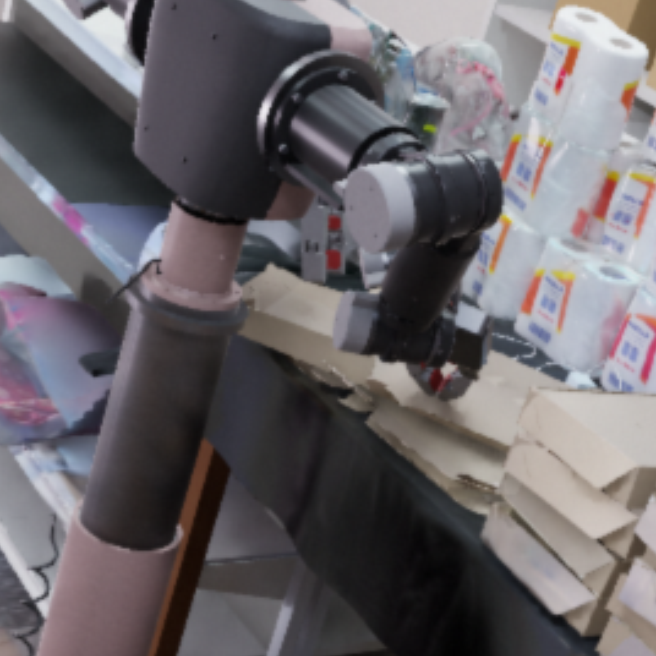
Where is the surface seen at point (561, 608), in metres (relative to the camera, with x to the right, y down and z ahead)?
(0.299, 0.358, 2.179)

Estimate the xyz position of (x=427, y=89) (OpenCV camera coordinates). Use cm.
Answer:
(18.4, -44.1, 322.2)

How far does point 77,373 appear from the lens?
357.1 cm

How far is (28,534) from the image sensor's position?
3707mm

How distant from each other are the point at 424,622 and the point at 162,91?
2.675ft

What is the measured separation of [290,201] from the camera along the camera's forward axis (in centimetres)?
213.6

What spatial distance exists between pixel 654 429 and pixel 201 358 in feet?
1.962

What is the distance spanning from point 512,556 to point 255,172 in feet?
2.043

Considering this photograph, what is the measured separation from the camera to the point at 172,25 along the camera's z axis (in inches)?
83.78

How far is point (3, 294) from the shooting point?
372.0cm

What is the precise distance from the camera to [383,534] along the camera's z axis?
2.469 metres

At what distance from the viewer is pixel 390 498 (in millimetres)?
2466

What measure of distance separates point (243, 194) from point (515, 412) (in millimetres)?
815

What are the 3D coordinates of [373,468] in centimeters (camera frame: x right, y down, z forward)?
(6.6, 20.6, 250.7)

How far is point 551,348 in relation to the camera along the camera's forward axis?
304.1cm

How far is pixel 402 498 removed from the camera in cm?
244.0
